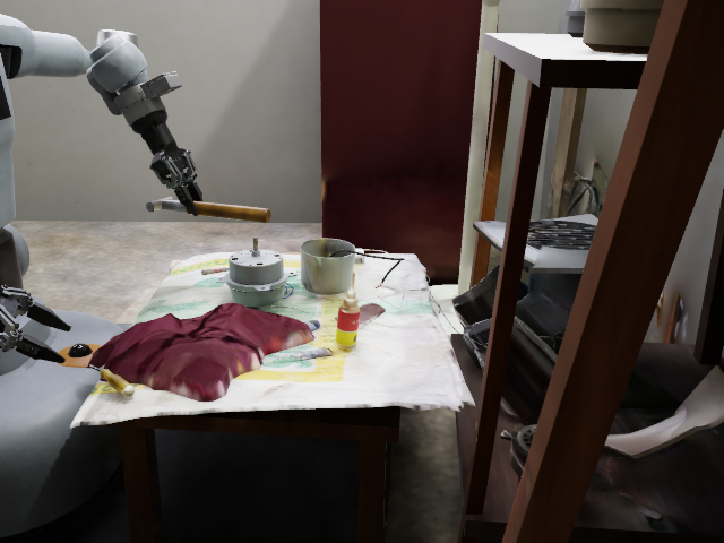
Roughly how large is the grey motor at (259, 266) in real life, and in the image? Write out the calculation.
Actual span ≈ 10.2 cm
Endpoints: (228, 266), (283, 266)
Span in pixels = 283 - 228 = 55 px
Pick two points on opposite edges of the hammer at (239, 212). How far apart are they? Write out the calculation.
Actual span ≈ 14.9 cm
Endpoints: (195, 208), (271, 216)
Span in pixels = √((271 - 195)² + (216 - 208)²) = 76 px
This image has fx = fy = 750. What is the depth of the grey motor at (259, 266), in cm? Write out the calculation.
Depth = focal length × actual span / span in pixels = 750 × 10.2 / 55 = 139.1 cm
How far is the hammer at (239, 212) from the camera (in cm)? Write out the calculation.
Depth = focal length × actual span / span in pixels = 750 × 14.9 / 76 = 147.0 cm
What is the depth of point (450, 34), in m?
2.173
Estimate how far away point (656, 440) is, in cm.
109.3
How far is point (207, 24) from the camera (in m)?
2.822
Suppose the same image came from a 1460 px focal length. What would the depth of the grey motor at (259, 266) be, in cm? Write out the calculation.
Depth = focal length × actual span / span in pixels = 1460 × 10.2 / 55 = 270.8 cm
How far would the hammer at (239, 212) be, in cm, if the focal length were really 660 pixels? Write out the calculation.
Depth = focal length × actual span / span in pixels = 660 × 14.9 / 76 = 129.4 cm
